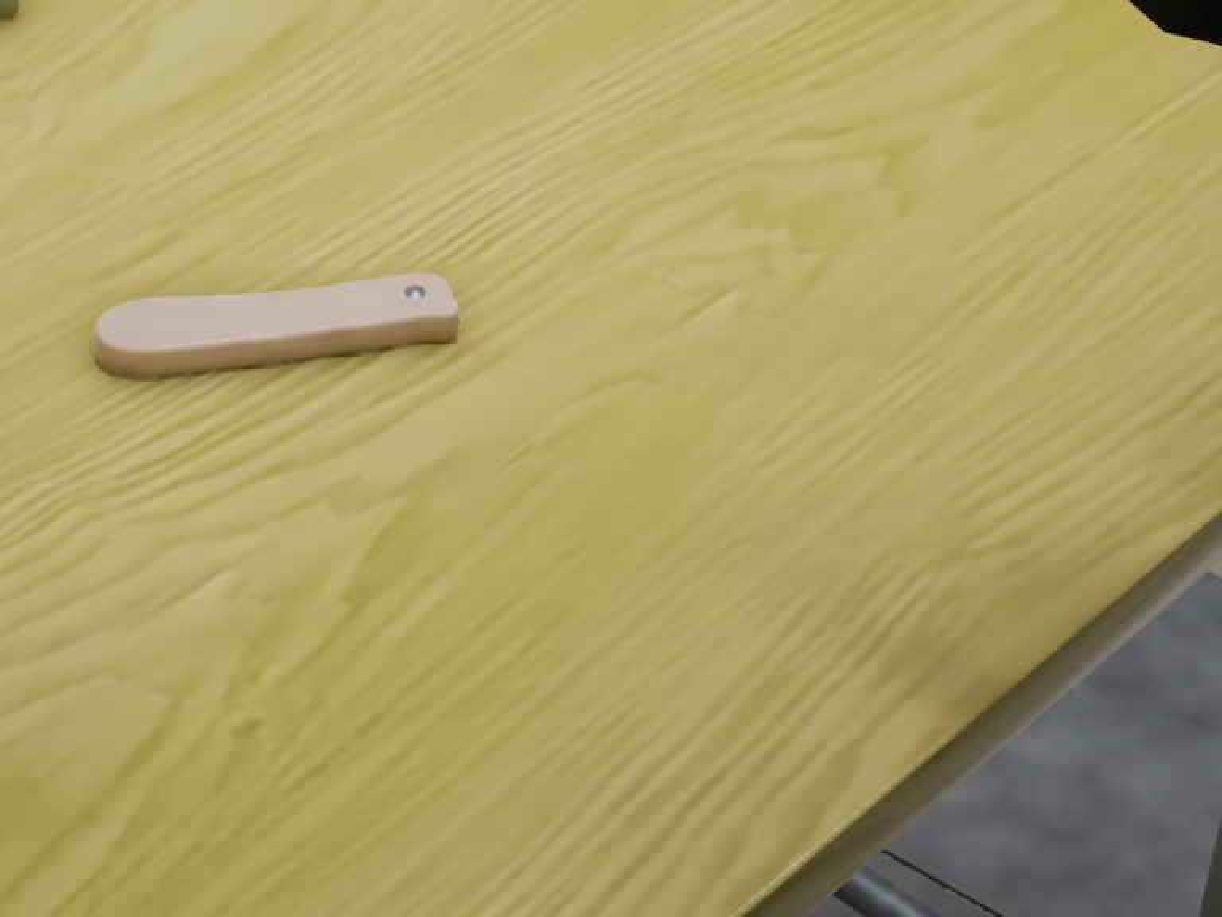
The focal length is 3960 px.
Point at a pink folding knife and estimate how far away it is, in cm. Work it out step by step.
Pixel: (123, 336)
Endpoints: (95, 341), (459, 307)
Span in the image = √((459 - 95)² + (341 - 307)²) = 366 px
Real span ≈ 10.1 cm
Depth = focal length × real span / span in the image = 3960 × 10.1 / 366 = 109.3 cm
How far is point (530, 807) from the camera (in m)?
0.974
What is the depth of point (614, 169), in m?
1.165
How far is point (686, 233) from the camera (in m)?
1.143
